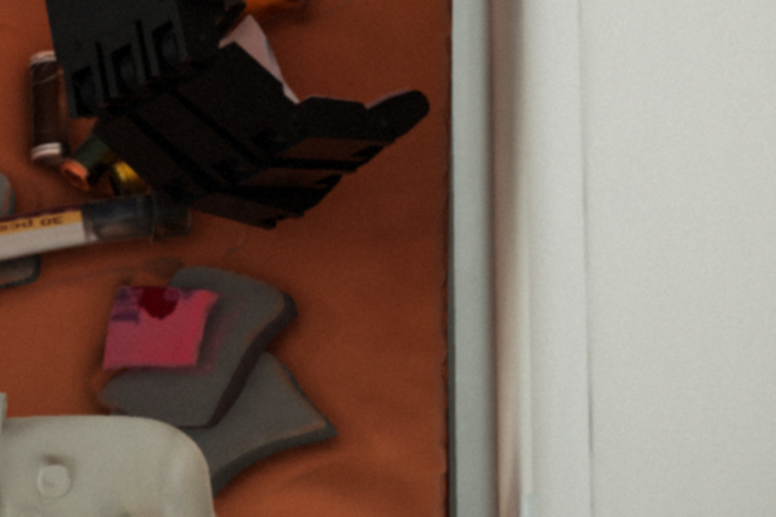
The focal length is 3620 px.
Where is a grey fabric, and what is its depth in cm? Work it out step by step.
Location: (168, 371)
Endpoints: (108, 325), (256, 362)
Size in the image = sqrt((256 - 108)^2 + (362 - 325)^2) = 153 px
Actual size ≈ 7.9 cm
Depth = focal length * actual size / size in the image = 3620 * 7.9 / 153 = 186.9 cm
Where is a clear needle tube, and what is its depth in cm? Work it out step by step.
Location: (31, 236)
Endpoints: (46, 208), (53, 250)
Size in the image = sqrt((53 - 46)^2 + (250 - 208)^2) = 43 px
Actual size ≈ 2.2 cm
Depth = focal length * actual size / size in the image = 3620 * 2.2 / 43 = 185.2 cm
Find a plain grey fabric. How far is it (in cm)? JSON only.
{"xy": [273, 407], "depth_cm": 182.2}
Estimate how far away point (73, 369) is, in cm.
185.0
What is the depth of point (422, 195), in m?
1.885
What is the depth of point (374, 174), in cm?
189.0
